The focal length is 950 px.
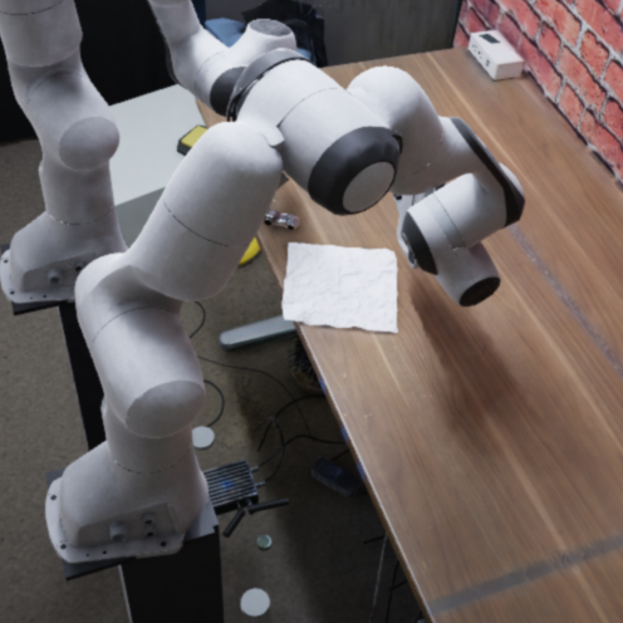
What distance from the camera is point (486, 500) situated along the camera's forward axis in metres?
1.39

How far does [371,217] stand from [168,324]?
78.5cm

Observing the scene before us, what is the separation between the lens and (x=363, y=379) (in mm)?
1535

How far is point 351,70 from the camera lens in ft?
7.03

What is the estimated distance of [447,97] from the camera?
208.8 cm

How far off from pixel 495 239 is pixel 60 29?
875 mm

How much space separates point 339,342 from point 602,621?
58.5 cm

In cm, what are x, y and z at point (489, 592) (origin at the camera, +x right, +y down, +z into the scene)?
(24.0, 37.6, 129.6)

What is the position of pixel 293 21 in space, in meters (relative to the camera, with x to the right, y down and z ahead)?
(-0.060, -0.967, 3.134)

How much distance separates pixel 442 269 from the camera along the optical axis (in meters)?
1.37

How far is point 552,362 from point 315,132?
766mm

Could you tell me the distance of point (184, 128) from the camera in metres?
2.91

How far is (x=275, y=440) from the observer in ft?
8.21

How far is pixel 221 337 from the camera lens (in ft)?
8.84
